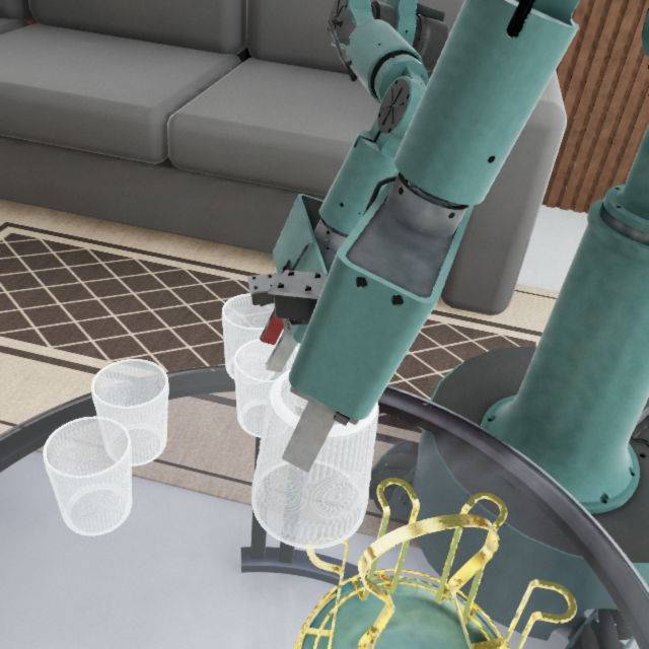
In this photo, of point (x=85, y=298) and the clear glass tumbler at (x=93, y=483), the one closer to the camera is the clear glass tumbler at (x=93, y=483).
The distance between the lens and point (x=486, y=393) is 116.4 cm.
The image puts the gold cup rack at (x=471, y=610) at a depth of 59.8 cm.
